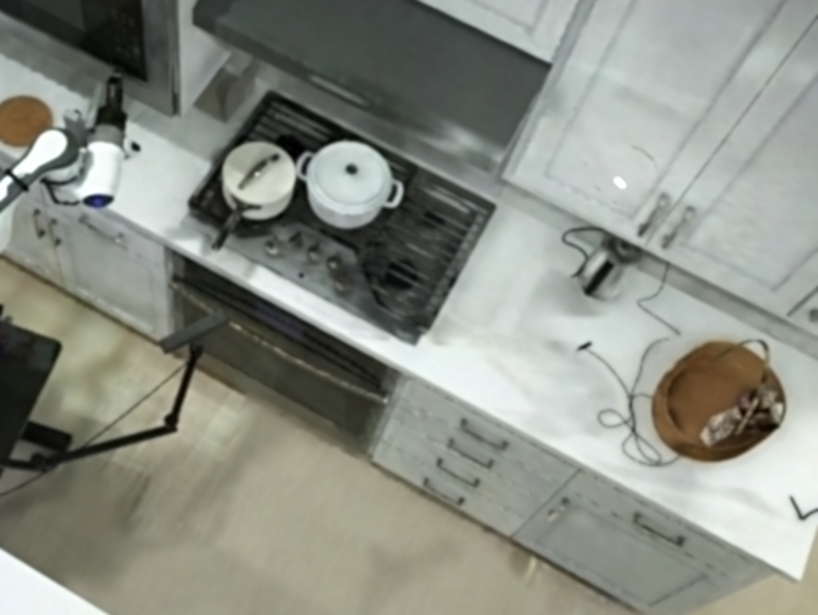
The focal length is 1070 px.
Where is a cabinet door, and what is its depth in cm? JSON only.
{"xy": [686, 70], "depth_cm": 209.4}
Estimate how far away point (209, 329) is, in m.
2.494
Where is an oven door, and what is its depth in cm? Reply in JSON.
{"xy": [327, 382], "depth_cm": 330.8}
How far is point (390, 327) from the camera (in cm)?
298.5
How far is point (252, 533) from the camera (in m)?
3.636
